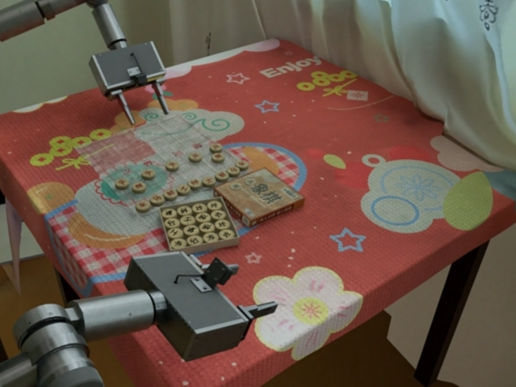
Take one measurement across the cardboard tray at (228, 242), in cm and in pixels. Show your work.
Real size ≈ 12.3 cm
Edges: (164, 232), (231, 219)
Apparent size = √((231 − 164)² + (232 − 219)²) = 68 px
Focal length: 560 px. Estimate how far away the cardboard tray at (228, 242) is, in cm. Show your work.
Distance from the camera = focal length × real size ÷ apparent size = 560 × 12.3 ÷ 68 = 101.3 cm
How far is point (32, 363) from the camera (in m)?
0.527
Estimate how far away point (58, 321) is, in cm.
57.1
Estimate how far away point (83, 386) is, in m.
0.518
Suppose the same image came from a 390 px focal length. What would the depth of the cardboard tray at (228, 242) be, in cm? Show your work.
Distance from the camera = focal length × real size ÷ apparent size = 390 × 12.3 ÷ 68 = 70.5 cm
